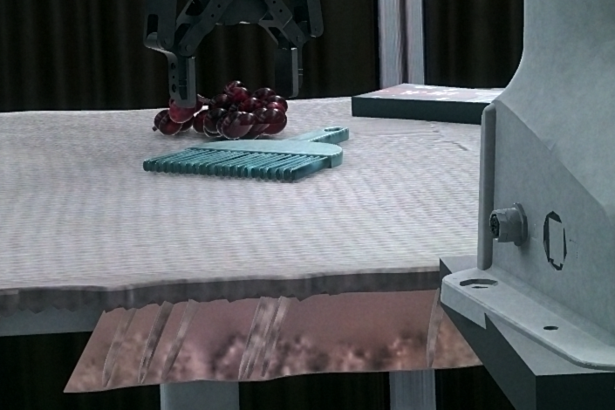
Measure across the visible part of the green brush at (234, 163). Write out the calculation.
Actual size: about 12.4 cm
Edge pixels: (165, 172), (342, 150)
Size in the image = sqrt((342 - 165)^2 + (172 - 150)^2) = 178 px
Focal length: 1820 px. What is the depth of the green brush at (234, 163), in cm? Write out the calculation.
Distance = focal length * actual size / size in the image = 1820 * 12.4 / 178 = 126.8 cm
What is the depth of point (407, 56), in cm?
187.4
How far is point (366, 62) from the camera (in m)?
1.874
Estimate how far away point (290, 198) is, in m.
1.130
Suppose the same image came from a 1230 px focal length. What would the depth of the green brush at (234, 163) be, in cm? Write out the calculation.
Distance = focal length * actual size / size in the image = 1230 * 12.4 / 178 = 85.7 cm
